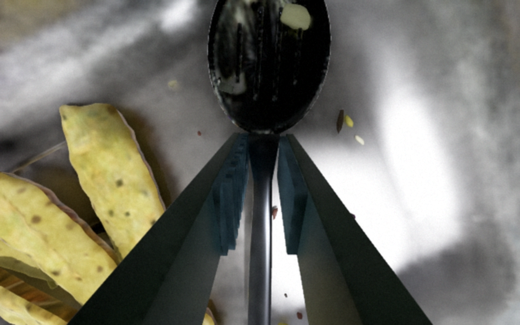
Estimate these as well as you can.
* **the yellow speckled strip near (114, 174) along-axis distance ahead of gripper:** 1.4 centimeters.
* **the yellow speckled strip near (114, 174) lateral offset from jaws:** Left: 9.8 centimeters.
